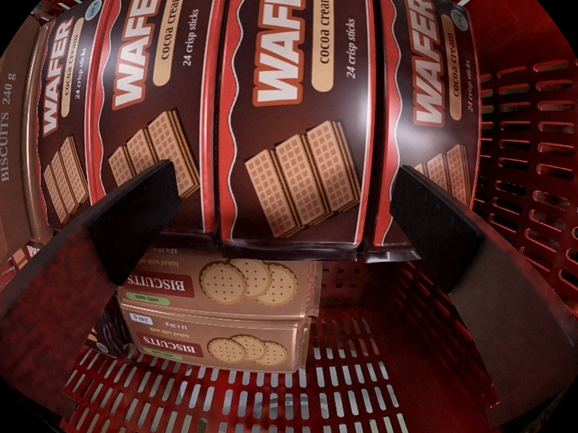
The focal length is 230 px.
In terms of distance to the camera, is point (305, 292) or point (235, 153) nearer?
point (235, 153)

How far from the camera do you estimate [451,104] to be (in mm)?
105

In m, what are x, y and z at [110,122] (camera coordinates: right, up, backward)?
(-0.107, 0.057, -0.098)

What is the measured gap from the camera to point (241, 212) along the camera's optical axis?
0.403ft

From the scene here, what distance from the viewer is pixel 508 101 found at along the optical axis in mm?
102

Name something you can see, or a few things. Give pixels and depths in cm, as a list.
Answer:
- red plastic crate (420, 388): 17.3 cm
- dark red snack box (299, 166): 11.6 cm
- biscuit pack (263, 355): 19.9 cm

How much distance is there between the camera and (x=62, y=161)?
0.102 m

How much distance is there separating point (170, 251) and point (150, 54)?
0.148 m

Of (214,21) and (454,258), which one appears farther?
(214,21)

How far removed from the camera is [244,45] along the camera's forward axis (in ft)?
0.309

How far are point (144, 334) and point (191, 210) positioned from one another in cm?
18.7

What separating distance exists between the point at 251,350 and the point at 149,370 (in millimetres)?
132

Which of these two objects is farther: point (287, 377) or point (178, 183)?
point (287, 377)

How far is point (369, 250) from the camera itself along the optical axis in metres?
0.138

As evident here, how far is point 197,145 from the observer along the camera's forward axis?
108 mm

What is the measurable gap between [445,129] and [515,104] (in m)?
0.089

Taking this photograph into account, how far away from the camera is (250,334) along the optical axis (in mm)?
190

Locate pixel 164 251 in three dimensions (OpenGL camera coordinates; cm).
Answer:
(-10.5, -3.0, -17.0)
